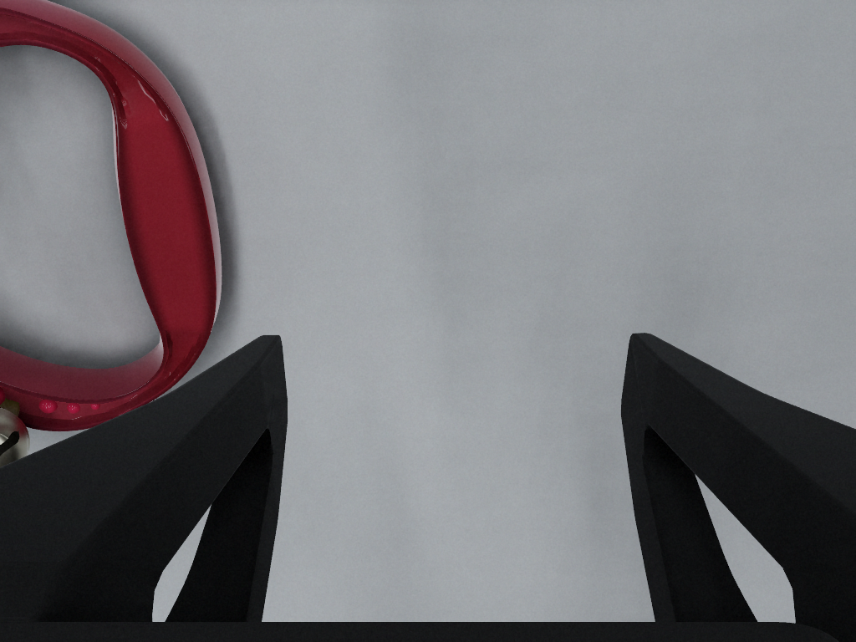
In the left-right direction, the handbell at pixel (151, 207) is displaced from the claw by 6 cm to the left.
From the look of it, the handbell is 21 cm from the camera.
For the fingertips to be even with the spot at pixel (420, 136), the arm must advance 9 cm.
The approach-axis offset between the TCP and the spot at pixel (578, 544) is 9 cm.
